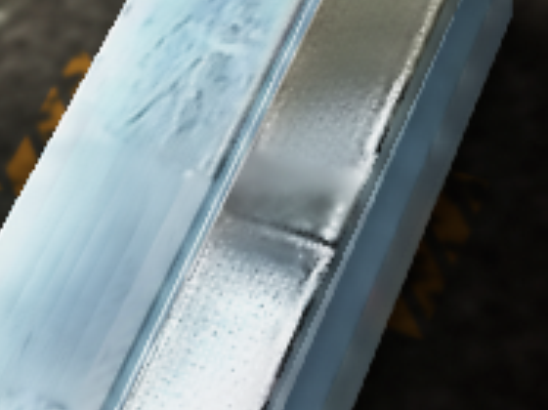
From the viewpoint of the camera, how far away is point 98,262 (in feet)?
2.360

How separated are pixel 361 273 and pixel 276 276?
4.2 centimetres

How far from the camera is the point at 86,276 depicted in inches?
28.19

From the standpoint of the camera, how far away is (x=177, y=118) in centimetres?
75.5

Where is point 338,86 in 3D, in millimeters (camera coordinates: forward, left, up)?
(726, -26, 48)

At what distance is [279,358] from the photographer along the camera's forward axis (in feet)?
2.167

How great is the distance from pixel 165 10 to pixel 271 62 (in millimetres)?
56

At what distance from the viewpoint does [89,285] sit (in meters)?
0.714

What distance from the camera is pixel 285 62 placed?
2.513 ft

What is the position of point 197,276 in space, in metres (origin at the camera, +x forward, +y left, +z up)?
(0.683, 0.029, -0.027)

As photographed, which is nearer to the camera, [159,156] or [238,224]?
[238,224]

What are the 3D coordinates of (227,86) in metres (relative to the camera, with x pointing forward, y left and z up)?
(0.761, 0.020, 0.050)

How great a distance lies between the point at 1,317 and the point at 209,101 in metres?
0.129

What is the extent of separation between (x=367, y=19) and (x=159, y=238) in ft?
0.413

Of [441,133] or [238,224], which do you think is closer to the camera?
[238,224]

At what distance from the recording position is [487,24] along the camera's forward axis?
78.1 cm

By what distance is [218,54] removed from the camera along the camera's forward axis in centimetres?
77.1

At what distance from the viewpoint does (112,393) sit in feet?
2.255

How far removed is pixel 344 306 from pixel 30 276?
4.98 inches

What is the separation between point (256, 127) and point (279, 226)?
0.070 m
